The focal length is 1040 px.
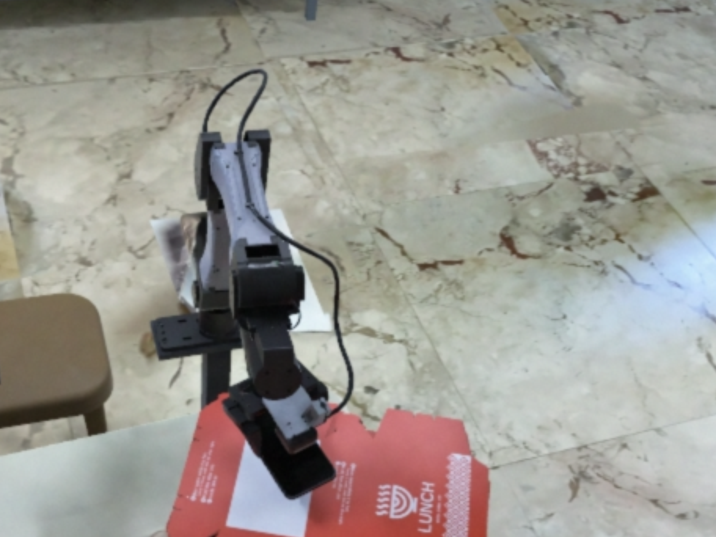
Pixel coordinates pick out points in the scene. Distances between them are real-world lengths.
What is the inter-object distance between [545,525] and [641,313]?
2.712ft

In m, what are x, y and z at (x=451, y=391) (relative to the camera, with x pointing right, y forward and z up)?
(0.240, 2.673, -0.317)

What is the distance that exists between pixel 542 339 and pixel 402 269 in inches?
17.56

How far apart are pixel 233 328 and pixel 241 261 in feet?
1.682

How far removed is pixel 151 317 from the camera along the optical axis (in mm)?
2744

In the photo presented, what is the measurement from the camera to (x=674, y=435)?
2.650 metres

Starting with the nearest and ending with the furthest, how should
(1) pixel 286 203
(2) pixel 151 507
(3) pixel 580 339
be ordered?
(2) pixel 151 507, (3) pixel 580 339, (1) pixel 286 203

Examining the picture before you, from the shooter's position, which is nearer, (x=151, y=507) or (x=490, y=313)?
(x=151, y=507)

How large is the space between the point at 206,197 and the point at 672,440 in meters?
1.668

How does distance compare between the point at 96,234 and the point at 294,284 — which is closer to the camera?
the point at 294,284

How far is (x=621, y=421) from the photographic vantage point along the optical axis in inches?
104.91

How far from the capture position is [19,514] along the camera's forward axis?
4.715 ft

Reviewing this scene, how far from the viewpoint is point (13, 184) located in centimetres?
307.9

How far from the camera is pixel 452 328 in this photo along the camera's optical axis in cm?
284.3

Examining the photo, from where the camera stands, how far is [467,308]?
290.9 centimetres

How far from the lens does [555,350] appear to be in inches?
111.23

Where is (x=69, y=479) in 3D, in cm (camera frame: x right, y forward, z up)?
(-41.9, 148.9, -30.6)
